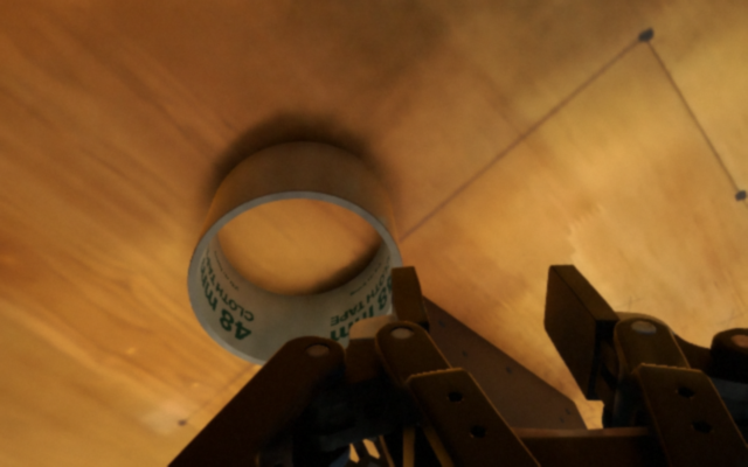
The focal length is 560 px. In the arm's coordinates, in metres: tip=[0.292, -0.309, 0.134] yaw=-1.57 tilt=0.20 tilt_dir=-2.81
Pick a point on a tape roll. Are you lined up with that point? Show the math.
Tape roll: pixel (279, 169)
Where the gripper would land: (428, 167)
Error right in the picture ≈ -0.063 m
Error up in the picture ≈ 0.014 m
Picture right, in the arm's axes = (cos(yaw), sin(yaw)) = (cos(-1.57), sin(-1.57)) = (0.001, -1.000)
Picture up, in the arm's axes = (-sin(yaw), cos(yaw)) = (1.000, 0.001)
Move = error right × picture right + error up × picture up = -0.063 × (0.001, -1.000) + 0.014 × (1.000, 0.001) = (0.014, 0.063) m
Target = tip + move = (0.292, -0.309) + (0.014, 0.063) = (0.306, -0.246) m
Distance to move = √(0.014² + 0.063²) = 0.065 m
Lined up (within 0.02 m)? 0.065 ≥ 0.02, so no
